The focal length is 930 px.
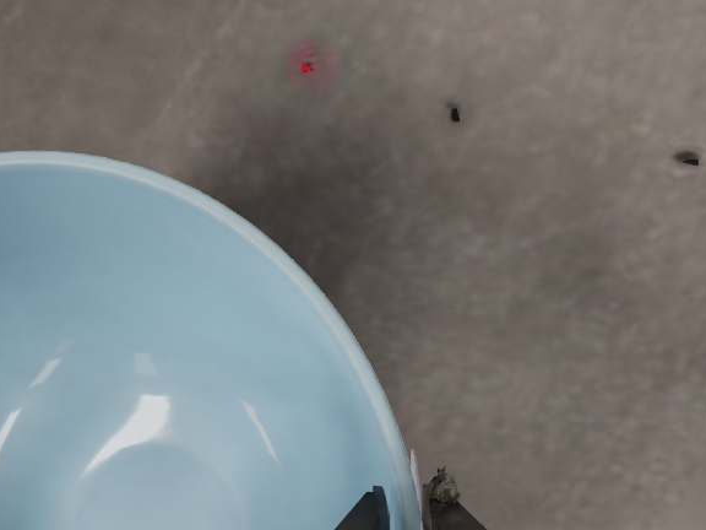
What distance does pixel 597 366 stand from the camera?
0.643 feet

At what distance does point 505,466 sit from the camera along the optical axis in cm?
19.6

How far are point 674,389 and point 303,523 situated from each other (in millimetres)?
83

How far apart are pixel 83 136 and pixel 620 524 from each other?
0.152 meters

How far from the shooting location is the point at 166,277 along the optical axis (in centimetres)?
16.2

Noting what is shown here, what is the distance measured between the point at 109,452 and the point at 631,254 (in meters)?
0.115

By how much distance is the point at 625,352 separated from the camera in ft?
0.641

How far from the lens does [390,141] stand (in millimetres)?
213

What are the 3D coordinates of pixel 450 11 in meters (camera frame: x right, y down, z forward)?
(0.023, -0.059, 0.215)

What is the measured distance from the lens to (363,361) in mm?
116

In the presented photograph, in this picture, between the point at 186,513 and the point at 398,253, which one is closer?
the point at 186,513

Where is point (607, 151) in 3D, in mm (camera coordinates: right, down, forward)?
(56, -25, 203)

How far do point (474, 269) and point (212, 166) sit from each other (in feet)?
0.218

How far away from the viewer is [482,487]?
0.645ft

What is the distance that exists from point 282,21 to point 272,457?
0.351ft

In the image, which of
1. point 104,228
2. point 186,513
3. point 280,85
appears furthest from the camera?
point 280,85

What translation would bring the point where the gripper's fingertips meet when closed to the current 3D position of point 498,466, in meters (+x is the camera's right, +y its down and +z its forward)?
(0.024, 0.006, 0.062)

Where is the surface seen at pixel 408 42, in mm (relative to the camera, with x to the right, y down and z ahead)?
(13, -52, 216)

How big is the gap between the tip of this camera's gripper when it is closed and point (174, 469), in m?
0.059

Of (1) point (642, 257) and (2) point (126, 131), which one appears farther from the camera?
(2) point (126, 131)

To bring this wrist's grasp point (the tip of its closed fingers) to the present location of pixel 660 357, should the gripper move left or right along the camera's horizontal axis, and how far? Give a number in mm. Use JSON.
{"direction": "right", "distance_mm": 57}

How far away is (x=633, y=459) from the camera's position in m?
0.192

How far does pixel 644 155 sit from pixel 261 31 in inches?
3.69

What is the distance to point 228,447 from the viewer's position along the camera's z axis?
174 mm

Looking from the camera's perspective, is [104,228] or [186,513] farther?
[186,513]

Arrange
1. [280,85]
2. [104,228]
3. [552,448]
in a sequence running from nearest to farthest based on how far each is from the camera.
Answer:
1. [104,228]
2. [552,448]
3. [280,85]
